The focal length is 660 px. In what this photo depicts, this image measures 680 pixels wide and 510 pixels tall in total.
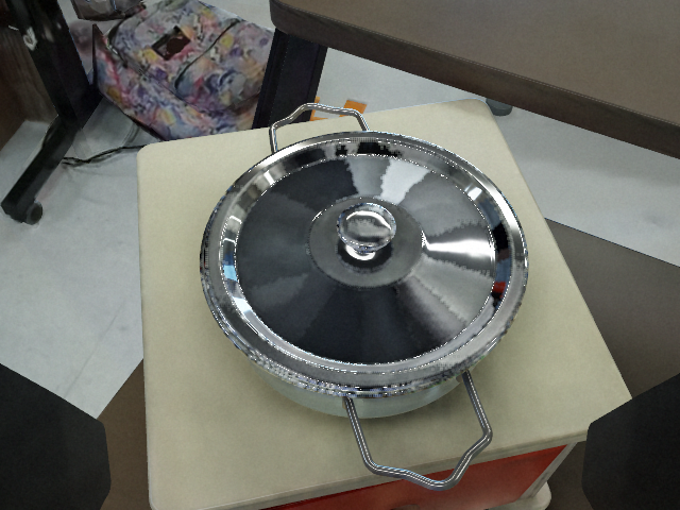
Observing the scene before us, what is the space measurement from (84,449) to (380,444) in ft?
0.38

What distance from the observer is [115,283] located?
4.037 feet

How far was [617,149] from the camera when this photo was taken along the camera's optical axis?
4.690 ft

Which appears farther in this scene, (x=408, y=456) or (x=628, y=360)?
(x=628, y=360)

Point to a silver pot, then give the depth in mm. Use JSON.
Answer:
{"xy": [411, 396], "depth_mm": 186}

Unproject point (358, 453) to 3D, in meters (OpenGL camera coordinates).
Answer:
(0.005, -0.058, -0.194)

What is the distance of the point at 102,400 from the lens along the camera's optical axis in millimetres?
1089

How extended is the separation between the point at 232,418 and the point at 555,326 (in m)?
0.11

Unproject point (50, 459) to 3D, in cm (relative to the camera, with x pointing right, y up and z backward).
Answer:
(-3.6, -2.6, -8.2)

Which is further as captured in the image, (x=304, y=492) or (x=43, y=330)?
(x=43, y=330)

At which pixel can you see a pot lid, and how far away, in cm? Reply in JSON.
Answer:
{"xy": [318, 259], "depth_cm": 19.5}

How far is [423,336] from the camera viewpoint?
0.601 ft

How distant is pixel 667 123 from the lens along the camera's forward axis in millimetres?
251

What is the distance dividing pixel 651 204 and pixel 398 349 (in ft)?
4.31

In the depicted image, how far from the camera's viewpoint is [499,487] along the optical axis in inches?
9.73

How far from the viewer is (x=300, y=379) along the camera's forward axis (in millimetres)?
173

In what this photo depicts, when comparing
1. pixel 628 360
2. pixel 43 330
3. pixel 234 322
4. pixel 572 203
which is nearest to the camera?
pixel 234 322

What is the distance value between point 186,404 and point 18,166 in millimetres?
1397

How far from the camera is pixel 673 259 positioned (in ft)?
4.10
